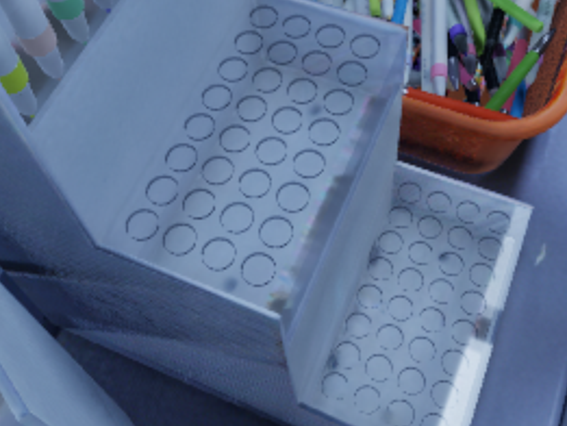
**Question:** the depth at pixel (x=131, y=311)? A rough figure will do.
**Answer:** 38 cm

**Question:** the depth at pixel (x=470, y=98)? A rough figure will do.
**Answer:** 52 cm

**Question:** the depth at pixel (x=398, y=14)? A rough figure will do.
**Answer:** 54 cm

